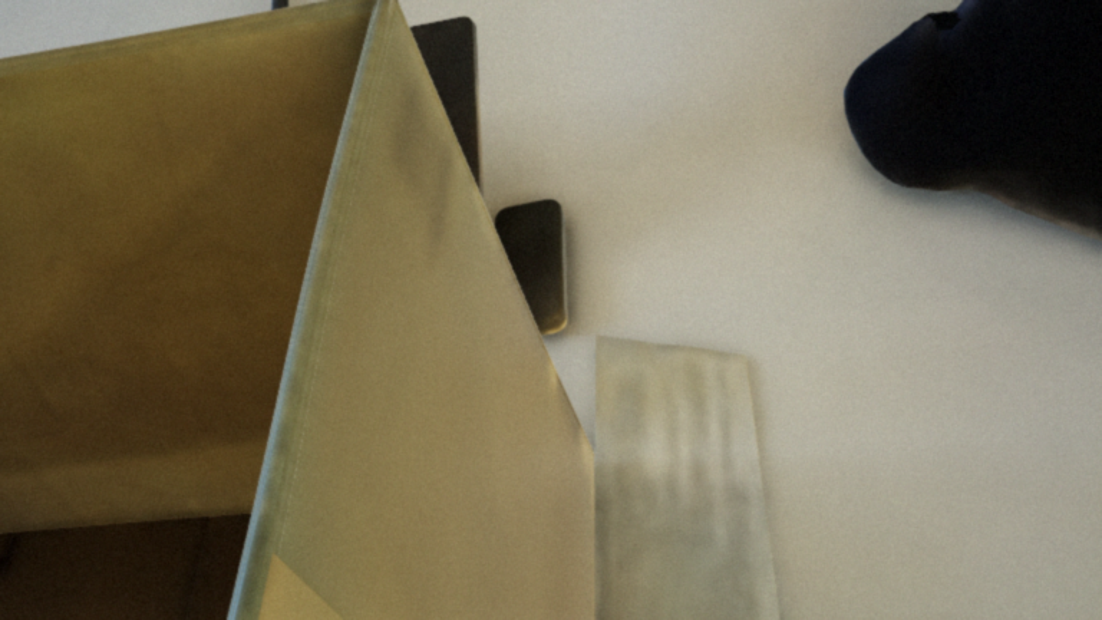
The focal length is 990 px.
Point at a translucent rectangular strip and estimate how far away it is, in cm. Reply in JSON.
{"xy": [669, 517], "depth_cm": 42.2}
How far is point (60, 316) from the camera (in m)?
0.301
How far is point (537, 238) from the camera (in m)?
0.515
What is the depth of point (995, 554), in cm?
38.5
